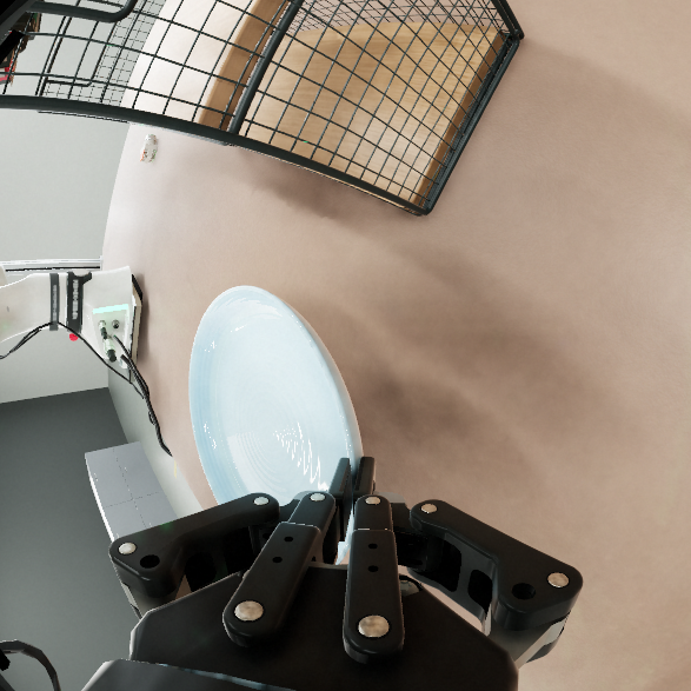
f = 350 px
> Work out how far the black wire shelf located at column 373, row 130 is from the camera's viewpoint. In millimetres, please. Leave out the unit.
226
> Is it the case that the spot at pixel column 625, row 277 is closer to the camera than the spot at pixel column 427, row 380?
yes
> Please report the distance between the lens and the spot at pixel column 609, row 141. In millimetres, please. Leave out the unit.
137
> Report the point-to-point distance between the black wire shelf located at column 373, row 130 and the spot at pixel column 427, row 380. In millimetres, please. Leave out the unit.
185
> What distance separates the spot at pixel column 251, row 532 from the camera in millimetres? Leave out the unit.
104
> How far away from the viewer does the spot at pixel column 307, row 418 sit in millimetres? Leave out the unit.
191
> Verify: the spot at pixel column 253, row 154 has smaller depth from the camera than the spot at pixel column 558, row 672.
no
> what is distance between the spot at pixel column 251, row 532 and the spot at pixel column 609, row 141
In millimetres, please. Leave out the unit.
254
